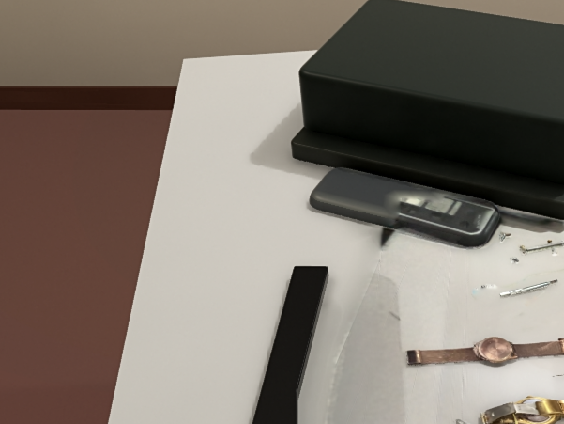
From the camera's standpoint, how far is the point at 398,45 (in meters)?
1.440

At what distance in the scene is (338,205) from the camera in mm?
1336

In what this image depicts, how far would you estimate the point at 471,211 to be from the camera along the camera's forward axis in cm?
129.3

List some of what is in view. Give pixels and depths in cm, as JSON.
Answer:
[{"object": "dark grey electronic gadget", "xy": [479, 213], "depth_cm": 128.7}, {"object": "gold watch", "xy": [530, 416], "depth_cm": 102.0}, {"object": "large dark box", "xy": [419, 115], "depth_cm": 134.3}]

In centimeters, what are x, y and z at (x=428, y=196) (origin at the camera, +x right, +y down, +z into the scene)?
(19.9, -2.2, 132.8)

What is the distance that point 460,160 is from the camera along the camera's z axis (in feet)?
4.440

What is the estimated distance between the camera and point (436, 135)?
134.9 centimetres

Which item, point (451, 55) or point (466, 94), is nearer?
point (466, 94)

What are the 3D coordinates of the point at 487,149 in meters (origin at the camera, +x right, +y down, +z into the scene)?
(0.279, -0.085, 1.320)

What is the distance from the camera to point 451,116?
4.323 ft

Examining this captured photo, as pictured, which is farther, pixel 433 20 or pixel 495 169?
pixel 433 20

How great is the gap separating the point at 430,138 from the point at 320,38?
159.0 cm

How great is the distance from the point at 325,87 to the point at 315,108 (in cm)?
4.2

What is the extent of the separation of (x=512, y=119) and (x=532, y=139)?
0.121 ft

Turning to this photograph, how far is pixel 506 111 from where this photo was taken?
1276 millimetres

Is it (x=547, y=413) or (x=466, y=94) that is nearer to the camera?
(x=547, y=413)

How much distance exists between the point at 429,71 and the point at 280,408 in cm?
55.6

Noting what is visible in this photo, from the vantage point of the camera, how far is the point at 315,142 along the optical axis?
4.713ft
